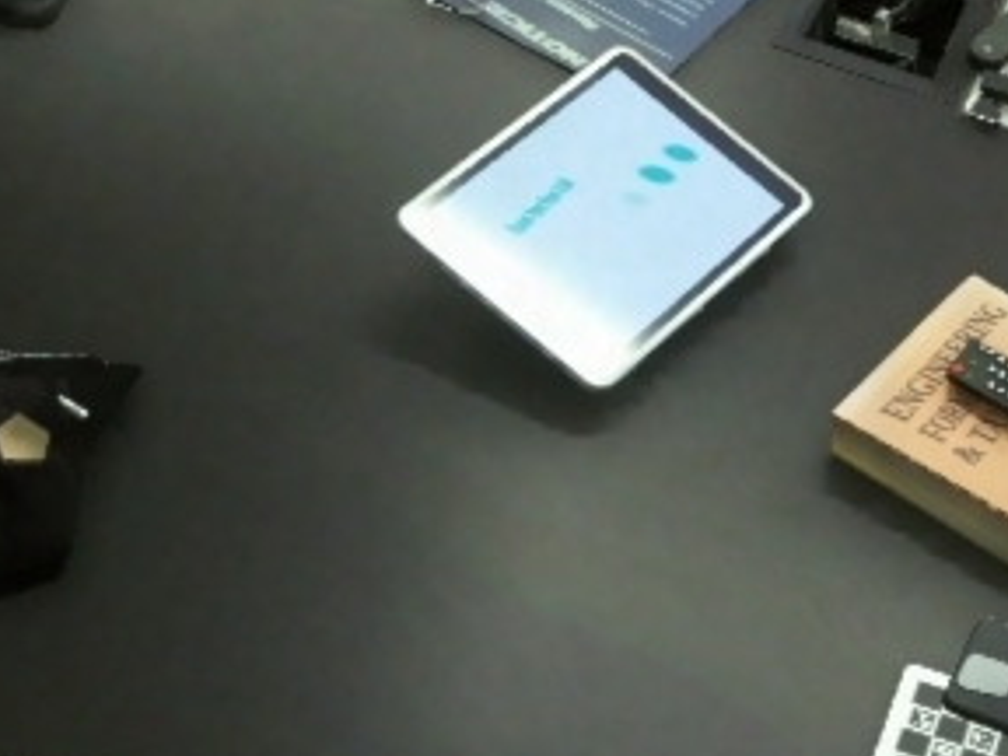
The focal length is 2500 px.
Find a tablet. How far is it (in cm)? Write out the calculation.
Location: (579, 218)
Edges: (519, 119), (694, 314)
Size in the image = sqrt((694 - 519)^2 + (314 - 119)^2) = 262 px
True size: about 19.5 cm
Depth = focal length * true size / size in the image = 2500 * 19.5 / 262 = 186.1 cm
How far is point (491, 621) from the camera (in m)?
1.588
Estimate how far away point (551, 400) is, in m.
1.721
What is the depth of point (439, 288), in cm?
177.4
